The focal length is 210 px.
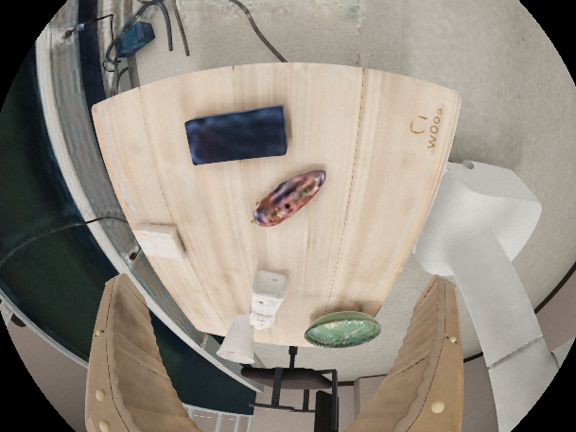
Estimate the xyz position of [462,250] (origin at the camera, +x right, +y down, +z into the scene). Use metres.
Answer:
(0.471, 0.096, 0.438)

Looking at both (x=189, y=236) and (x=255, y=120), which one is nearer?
(x=255, y=120)

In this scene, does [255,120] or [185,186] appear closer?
[255,120]

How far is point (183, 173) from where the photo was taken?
0.30 meters

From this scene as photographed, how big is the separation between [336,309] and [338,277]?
0.450ft

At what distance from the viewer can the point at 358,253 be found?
0.36 meters

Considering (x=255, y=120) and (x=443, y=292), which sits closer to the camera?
(x=443, y=292)

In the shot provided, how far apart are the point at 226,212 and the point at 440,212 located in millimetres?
584

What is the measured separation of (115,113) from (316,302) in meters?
0.56

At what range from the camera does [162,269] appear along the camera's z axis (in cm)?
47.4

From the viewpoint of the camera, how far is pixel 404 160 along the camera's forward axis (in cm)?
25.5

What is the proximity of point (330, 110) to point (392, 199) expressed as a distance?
0.16 metres

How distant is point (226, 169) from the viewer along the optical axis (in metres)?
0.29

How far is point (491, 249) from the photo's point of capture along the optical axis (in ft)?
1.19

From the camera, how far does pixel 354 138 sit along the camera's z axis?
248mm

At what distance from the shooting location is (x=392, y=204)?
0.978ft

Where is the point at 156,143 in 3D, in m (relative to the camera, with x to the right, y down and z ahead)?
(-0.204, -0.111, 0.273)

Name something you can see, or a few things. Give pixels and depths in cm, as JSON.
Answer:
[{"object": "charger", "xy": [138, 31], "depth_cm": 39.8}, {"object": "pale flat box", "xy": [169, 243], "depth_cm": 36.8}, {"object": "office chair", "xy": [326, 427], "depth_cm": 69.0}, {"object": "plastic cup", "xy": [243, 341], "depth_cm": 47.6}, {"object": "dark blue block", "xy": [249, 133], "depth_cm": 22.8}, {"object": "green ceramic bowl", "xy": [358, 329], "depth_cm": 53.3}]
